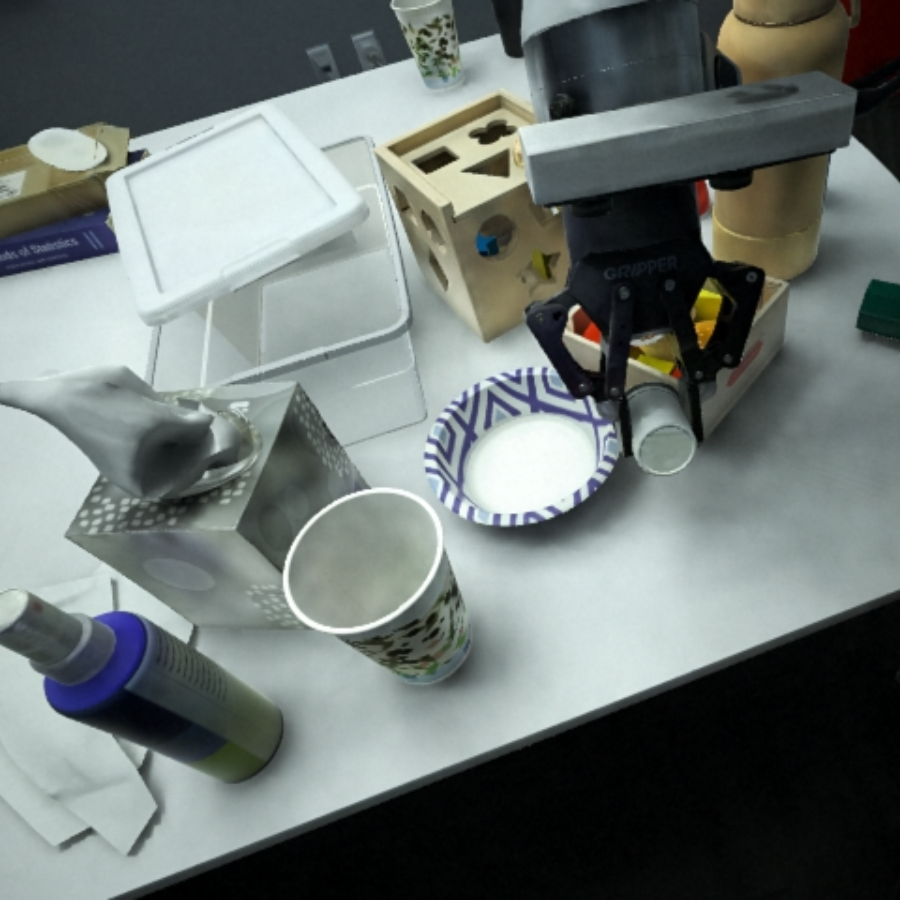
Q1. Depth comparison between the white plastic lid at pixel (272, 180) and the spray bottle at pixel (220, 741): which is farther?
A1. white plastic lid

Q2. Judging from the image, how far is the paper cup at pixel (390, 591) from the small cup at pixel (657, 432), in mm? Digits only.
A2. 204

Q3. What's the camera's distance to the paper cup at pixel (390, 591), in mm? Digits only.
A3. 439

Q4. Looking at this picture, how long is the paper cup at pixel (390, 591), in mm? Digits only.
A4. 118

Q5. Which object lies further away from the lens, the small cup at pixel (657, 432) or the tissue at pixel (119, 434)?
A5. small cup

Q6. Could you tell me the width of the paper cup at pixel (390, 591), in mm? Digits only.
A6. 83

